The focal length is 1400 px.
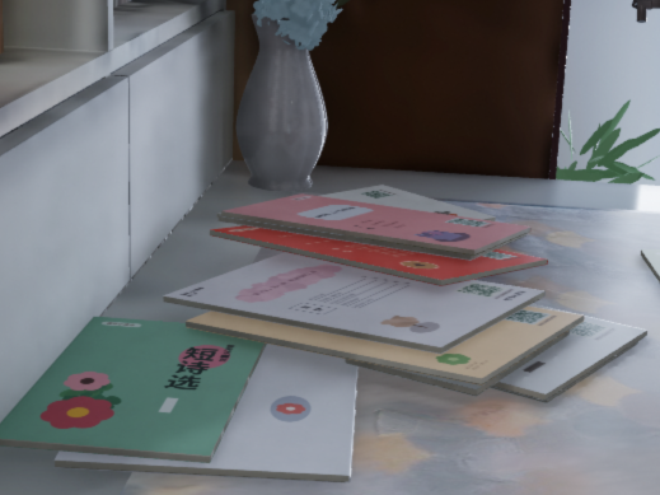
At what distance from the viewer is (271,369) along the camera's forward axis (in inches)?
37.44

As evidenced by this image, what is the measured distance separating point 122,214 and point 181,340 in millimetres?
165

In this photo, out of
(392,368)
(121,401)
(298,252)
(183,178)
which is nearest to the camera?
(121,401)

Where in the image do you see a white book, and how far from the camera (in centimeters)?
(291, 440), 83.7 centimeters

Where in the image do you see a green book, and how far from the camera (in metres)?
(146, 377), 0.915 metres

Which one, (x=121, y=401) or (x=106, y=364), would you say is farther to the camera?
(x=106, y=364)

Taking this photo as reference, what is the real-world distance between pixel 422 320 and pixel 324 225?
0.240m

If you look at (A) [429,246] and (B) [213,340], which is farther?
(A) [429,246]

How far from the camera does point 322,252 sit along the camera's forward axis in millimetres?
1141

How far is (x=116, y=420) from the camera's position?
33.23 inches

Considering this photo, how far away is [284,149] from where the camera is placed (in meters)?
1.444

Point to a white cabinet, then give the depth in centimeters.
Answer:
[167,159], 126.4 centimeters

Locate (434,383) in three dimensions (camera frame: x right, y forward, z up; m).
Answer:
(0.069, 0.918, -0.089)

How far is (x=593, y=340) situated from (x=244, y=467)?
1.090 ft

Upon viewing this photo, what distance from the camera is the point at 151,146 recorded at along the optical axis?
1.199 meters

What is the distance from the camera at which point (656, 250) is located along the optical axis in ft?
4.216

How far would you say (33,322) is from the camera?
89.3 centimetres

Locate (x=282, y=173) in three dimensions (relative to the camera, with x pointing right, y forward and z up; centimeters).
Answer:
(-4.9, 146.2, 7.7)

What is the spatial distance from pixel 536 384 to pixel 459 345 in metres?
0.061

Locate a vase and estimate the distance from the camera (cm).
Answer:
(272, 129), 143.8 cm

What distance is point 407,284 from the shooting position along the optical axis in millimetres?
1091
